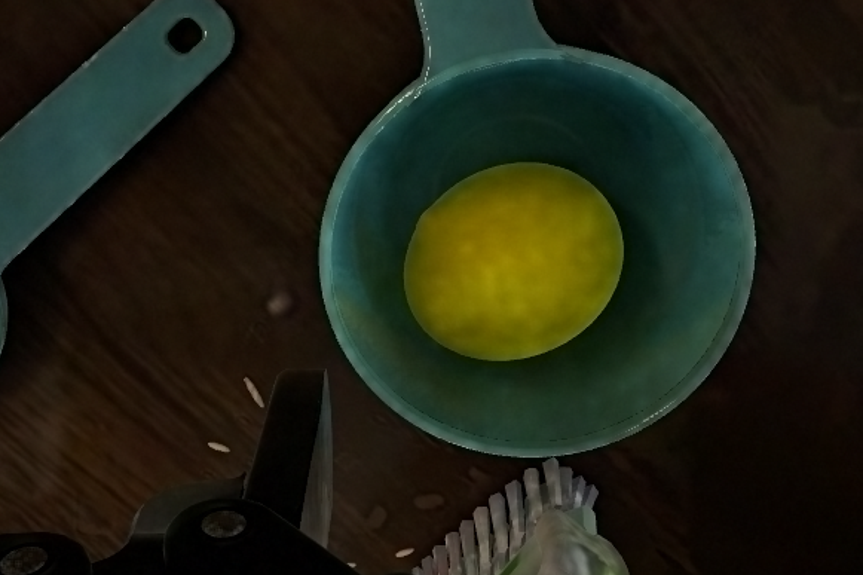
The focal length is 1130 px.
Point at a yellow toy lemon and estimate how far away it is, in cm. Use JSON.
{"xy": [533, 277], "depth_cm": 24.8}
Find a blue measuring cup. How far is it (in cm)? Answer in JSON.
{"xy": [138, 60], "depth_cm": 27.2}
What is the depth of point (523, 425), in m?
0.26
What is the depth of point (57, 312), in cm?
30.8
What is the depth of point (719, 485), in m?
0.32
